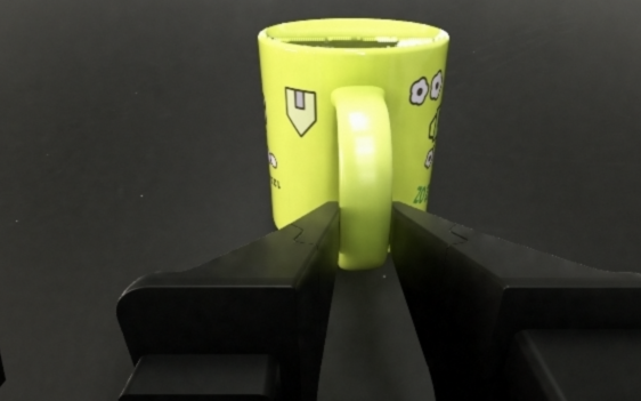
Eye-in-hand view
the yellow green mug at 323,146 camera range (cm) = 14.6
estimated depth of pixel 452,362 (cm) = 7.9
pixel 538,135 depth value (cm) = 26.4
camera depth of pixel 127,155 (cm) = 26.1
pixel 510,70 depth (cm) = 31.7
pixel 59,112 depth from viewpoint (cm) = 29.2
